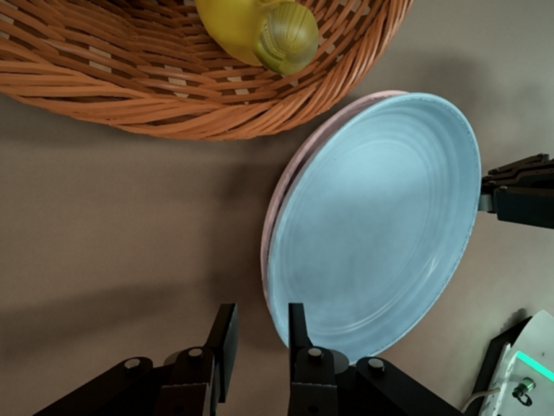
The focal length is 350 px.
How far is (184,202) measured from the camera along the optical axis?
7.73 inches

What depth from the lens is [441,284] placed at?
11.90 inches

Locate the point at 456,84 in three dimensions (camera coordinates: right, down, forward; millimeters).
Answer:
(160, -110, 311)

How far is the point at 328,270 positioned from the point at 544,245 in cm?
54.9

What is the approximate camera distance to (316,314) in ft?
0.853

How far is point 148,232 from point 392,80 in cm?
20.3

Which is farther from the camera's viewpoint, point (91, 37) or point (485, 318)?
point (485, 318)

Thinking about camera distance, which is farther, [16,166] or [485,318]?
[485,318]

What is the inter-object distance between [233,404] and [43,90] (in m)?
0.257

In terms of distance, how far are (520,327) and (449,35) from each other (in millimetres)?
592

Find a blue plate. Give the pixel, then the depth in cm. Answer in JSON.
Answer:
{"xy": [377, 282], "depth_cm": 28.8}

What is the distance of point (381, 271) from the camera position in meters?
0.285

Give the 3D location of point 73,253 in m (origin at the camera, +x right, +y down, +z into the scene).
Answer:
(-0.100, 0.022, 0.171)

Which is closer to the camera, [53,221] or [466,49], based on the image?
[53,221]

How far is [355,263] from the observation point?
26.4 centimetres

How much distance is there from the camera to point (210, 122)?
12.3cm

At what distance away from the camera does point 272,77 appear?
0.491ft

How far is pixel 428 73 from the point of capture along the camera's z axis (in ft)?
0.931
